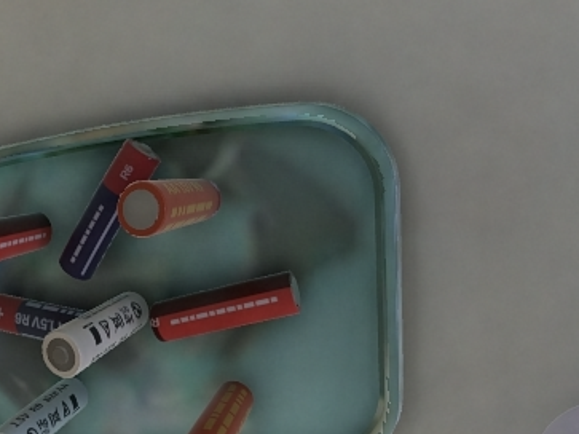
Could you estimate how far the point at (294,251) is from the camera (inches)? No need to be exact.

about 7 inches

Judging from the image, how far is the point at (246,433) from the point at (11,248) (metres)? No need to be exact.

about 0.10 metres

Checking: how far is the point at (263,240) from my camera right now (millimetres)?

about 169 millimetres

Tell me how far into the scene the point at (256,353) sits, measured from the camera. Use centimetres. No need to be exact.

about 17 centimetres

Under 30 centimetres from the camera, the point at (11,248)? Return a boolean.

true

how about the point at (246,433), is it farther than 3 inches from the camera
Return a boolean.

true

